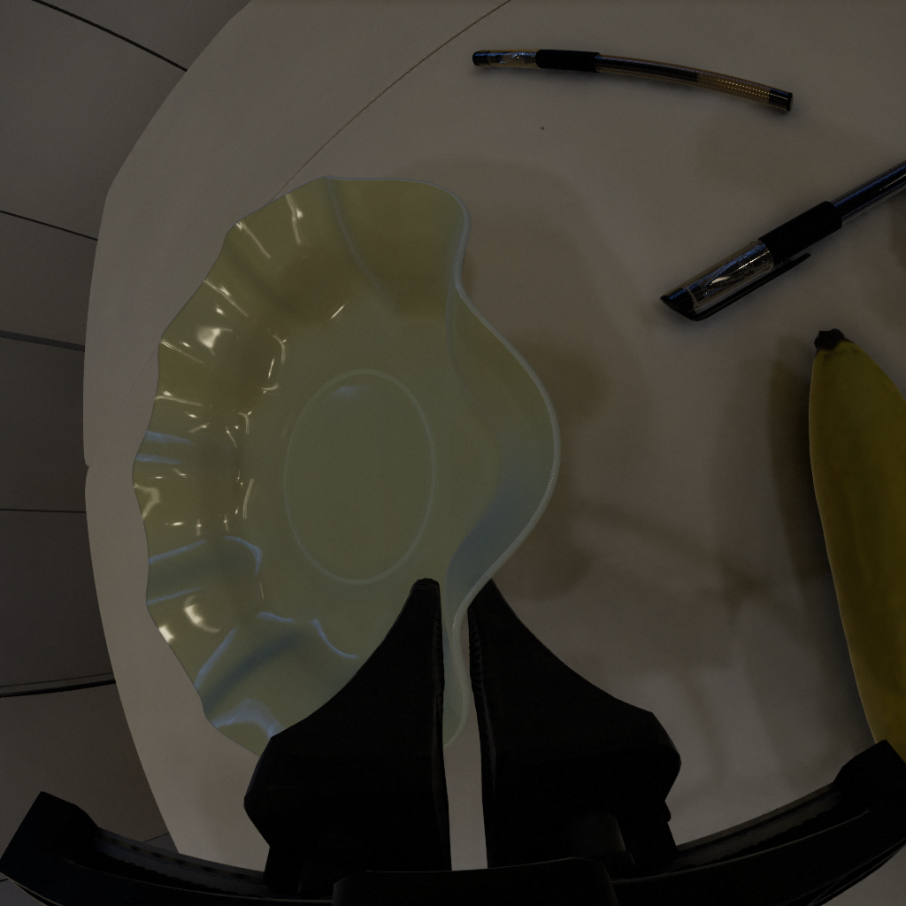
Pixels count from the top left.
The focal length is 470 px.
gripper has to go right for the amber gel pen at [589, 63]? Yes.
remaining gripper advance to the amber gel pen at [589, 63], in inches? 3.3 inches.
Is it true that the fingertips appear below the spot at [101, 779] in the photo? No.
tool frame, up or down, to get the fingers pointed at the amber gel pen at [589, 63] Up.
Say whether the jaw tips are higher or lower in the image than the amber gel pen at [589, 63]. Lower.
